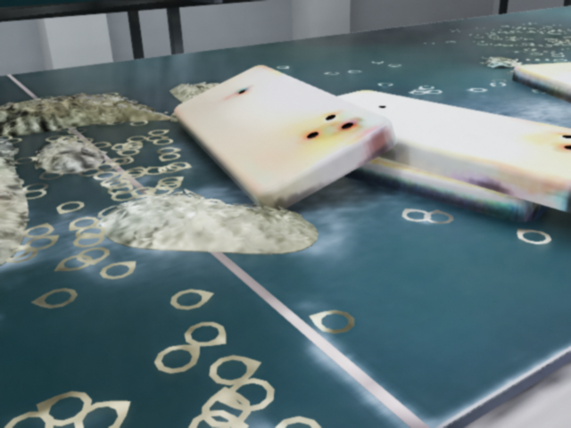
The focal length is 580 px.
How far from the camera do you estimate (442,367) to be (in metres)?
0.109

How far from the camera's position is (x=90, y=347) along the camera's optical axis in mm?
118

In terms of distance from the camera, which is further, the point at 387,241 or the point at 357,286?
the point at 387,241

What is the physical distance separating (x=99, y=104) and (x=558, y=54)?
0.317 metres

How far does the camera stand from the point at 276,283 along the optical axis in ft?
0.456

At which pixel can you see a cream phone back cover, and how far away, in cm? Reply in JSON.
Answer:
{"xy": [292, 145], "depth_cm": 19.0}

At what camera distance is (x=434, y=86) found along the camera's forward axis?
12.98 inches

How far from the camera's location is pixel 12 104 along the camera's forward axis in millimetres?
284

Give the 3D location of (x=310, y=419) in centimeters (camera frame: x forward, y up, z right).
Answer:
(9.7, -3.5, 0.4)

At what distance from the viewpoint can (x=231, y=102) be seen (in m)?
0.248

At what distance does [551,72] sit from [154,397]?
292 millimetres

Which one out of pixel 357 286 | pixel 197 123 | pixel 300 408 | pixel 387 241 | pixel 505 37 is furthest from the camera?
pixel 505 37

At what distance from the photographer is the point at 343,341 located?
0.117 meters

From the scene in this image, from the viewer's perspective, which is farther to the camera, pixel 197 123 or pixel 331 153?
pixel 197 123

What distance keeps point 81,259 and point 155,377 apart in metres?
0.055

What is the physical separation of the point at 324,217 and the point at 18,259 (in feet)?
0.281

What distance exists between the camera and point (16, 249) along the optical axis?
15.8cm

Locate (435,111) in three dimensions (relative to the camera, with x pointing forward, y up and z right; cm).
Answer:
(21.8, 3.9, 5.7)
